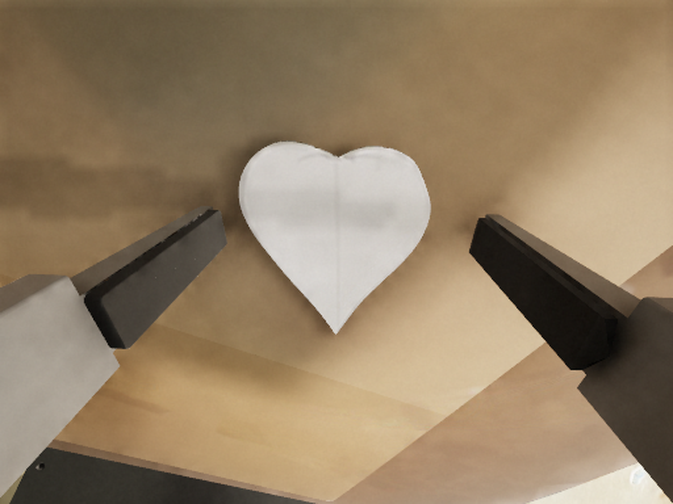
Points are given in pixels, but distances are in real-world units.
spatial distance point (168,294) to point (267,362): 4 inches
foreground pick, point (554,150) vs point (370,318): Point (554,150)
estimated 3D distance, point (324,320) to point (554,150): 4 inches
point (324,320) range from camera: 5 inches
range to point (423,159): 3 inches
